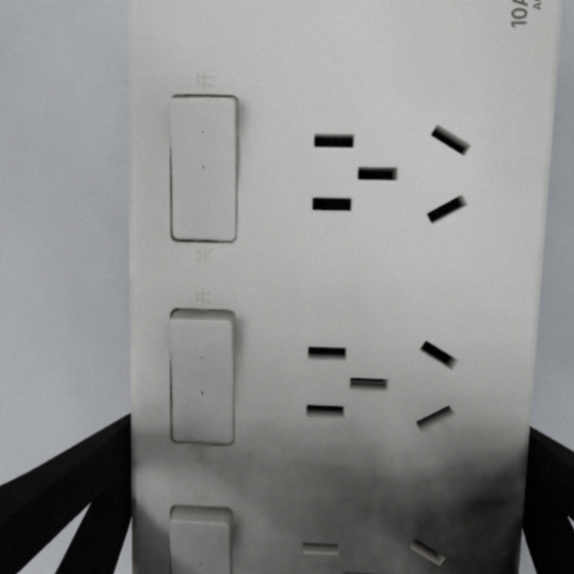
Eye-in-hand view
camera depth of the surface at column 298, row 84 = 9.0 centimetres
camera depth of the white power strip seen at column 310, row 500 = 10.3 centimetres
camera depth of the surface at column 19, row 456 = 22.8 centimetres
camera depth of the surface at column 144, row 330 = 10.0 centimetres
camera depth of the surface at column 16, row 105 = 20.7 centimetres
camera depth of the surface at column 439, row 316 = 9.5 centimetres
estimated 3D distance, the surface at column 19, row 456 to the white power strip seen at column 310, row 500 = 18.6 centimetres
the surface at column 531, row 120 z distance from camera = 8.8 centimetres
